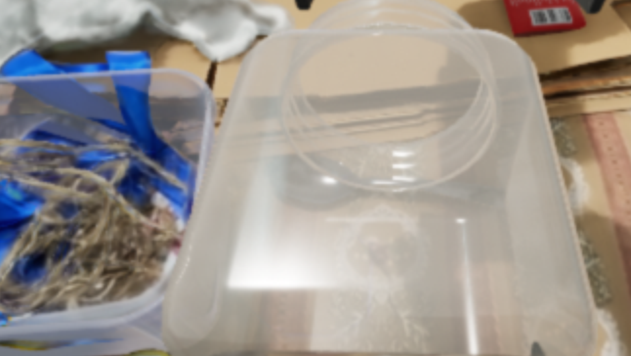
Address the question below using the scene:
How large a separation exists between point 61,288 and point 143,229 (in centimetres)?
6.0

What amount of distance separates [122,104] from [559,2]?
1.137 ft

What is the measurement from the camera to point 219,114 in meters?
0.403

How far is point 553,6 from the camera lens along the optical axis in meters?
0.406

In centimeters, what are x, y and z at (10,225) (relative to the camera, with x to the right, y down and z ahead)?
(-17.8, 2.9, 33.1)

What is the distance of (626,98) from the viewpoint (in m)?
0.372

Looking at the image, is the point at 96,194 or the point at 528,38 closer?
the point at 96,194

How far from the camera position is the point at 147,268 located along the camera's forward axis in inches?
12.19

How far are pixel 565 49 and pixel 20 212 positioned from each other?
1.281ft

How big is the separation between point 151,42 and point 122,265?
20.4 centimetres

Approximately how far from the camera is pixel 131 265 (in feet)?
1.004

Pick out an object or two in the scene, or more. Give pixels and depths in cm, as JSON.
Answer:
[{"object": "clear jar", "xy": [333, 220], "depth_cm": 7.0}]

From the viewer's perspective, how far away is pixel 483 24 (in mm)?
417

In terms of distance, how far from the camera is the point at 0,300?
0.953 ft

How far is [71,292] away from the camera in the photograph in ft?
0.920

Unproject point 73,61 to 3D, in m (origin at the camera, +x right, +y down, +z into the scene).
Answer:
(-0.180, -0.088, 0.420)
